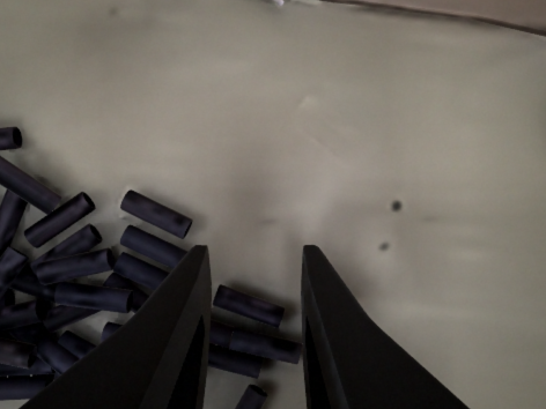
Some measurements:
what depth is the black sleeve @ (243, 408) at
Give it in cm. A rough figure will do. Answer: 15 centimetres.
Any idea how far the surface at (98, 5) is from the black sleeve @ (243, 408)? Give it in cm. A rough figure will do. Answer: 13 centimetres.
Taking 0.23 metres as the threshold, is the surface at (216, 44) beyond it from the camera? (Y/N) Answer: N.
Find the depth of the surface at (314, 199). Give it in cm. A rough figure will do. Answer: 16 centimetres.
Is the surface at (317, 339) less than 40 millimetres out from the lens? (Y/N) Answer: N.
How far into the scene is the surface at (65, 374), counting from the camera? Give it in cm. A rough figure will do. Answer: 7 centimetres.
